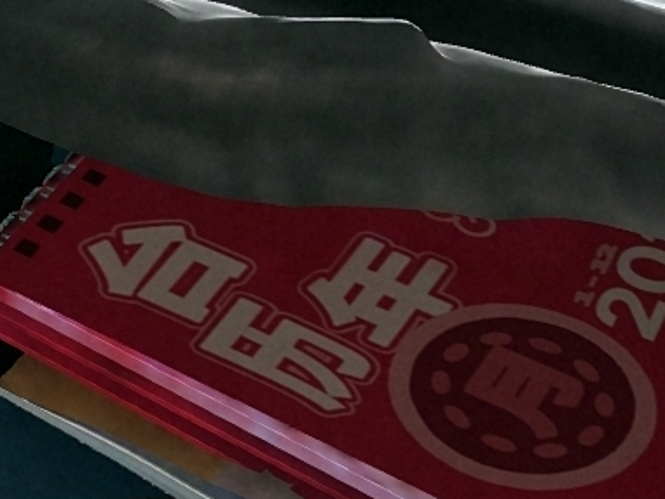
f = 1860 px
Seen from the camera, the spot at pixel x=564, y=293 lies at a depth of 38.6cm.
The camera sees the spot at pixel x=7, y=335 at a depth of 37.2cm.
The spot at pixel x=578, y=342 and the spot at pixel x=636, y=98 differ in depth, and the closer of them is the spot at pixel x=636, y=98.
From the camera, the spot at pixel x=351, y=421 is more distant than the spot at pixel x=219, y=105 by 9.4cm.
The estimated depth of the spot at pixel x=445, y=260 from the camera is 38.7cm.
